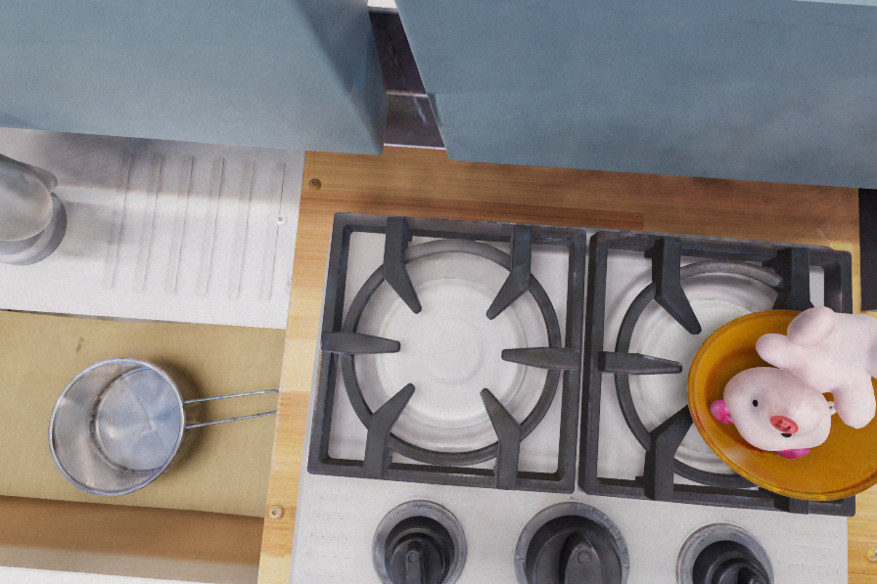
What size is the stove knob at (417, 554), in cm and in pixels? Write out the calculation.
Real size ~ 3.5 cm
Opposite edges: (392, 529), (444, 580)
Size in the image = sqrt((444 - 392)**2 + (580 - 529)**2) = 73 px
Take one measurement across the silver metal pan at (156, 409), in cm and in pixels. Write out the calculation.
Real size ~ 8.5 cm
Opposite edges: (127, 357), (183, 457)
Size in the image = sqrt((183 - 127)**2 + (457 - 357)**2) = 115 px
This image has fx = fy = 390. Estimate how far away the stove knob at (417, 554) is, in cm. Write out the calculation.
Distance = focal length * real size / size in the image = 390 * 3.5 / 73 = 18.7 cm
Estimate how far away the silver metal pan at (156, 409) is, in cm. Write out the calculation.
Distance = focal length * real size / size in the image = 390 * 8.5 / 115 = 28.8 cm
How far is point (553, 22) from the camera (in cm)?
7.7
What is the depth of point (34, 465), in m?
0.30
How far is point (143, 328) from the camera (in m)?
0.32
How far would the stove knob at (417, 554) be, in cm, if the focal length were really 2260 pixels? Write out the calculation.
Distance = focal length * real size / size in the image = 2260 * 3.5 / 73 = 108.4 cm
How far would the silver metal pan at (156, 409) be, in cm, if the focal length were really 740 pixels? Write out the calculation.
Distance = focal length * real size / size in the image = 740 * 8.5 / 115 = 54.7 cm
